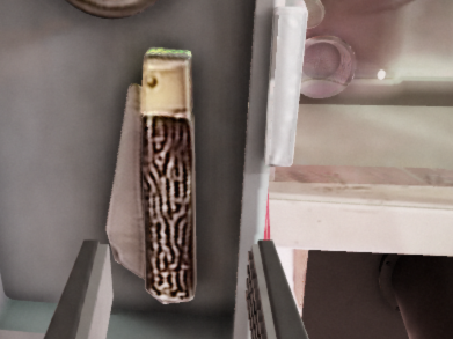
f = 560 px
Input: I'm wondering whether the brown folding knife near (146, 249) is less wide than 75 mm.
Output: Yes.
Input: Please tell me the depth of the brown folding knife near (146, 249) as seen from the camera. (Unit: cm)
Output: 21.1 cm.
